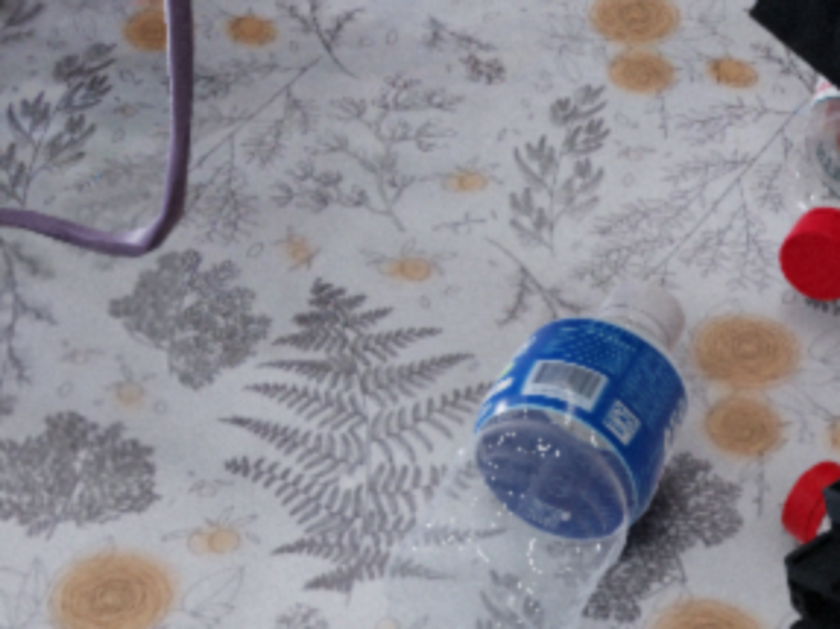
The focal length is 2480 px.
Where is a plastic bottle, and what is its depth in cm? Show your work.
Pixel: (540, 557)
Endpoints: (456, 448), (624, 543)
Size in pixels = √((624 − 456)² + (543 − 448)²) = 193 px
Real size ≈ 6.2 cm
Depth = focal length × real size ÷ size in pixels = 2480 × 6.2 ÷ 193 = 79.7 cm
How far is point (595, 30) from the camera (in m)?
1.062
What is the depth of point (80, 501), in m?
0.839
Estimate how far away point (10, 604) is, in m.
0.803
